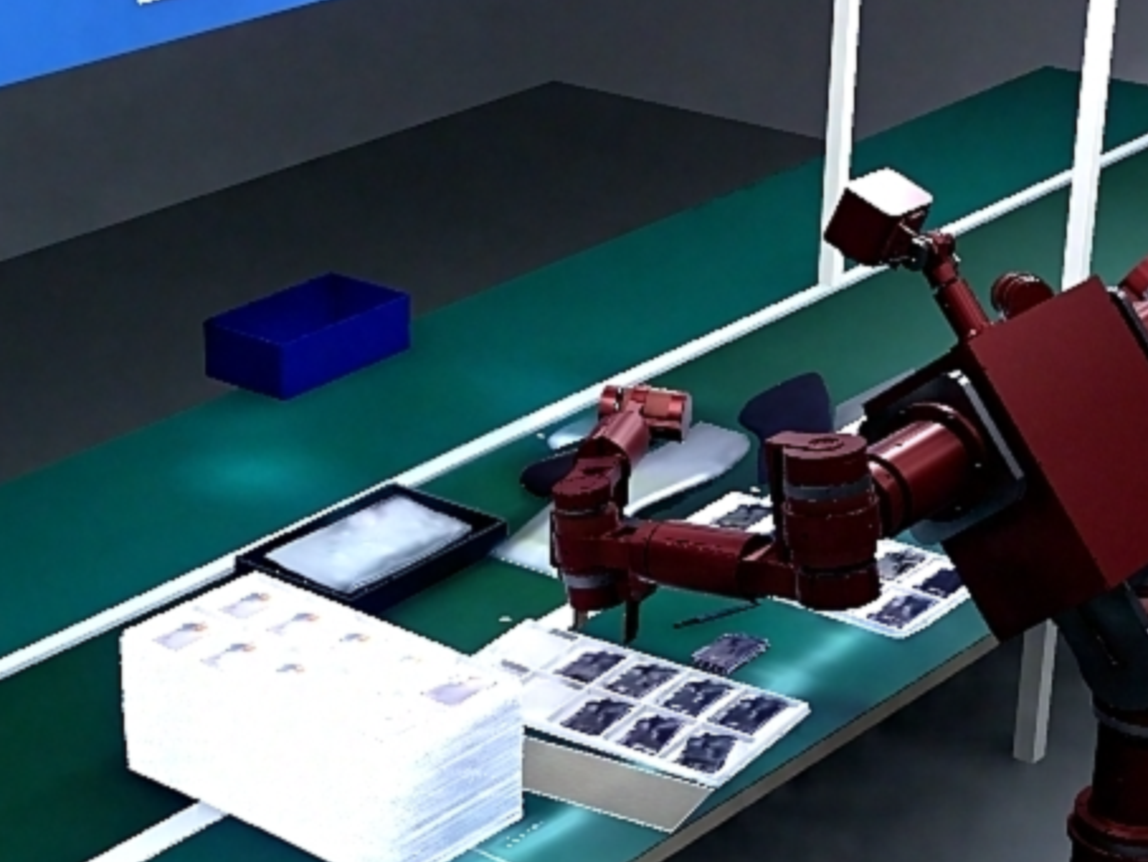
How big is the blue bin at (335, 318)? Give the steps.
True size ≈ 35.0 cm
Edges: (205, 375), (410, 297)
Size in pixels = √((410 − 205)² + (375 − 297)²) = 219 px
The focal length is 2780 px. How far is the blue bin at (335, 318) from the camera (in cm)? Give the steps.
Distance from the camera = focal length × true size ÷ size in pixels = 2780 × 35.0 ÷ 219 = 444.3 cm
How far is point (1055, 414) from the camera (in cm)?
296.6
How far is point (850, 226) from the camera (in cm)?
307.6
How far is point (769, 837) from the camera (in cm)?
450.4
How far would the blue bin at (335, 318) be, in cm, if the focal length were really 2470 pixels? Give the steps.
Distance from the camera = focal length × true size ÷ size in pixels = 2470 × 35.0 ÷ 219 = 394.7 cm
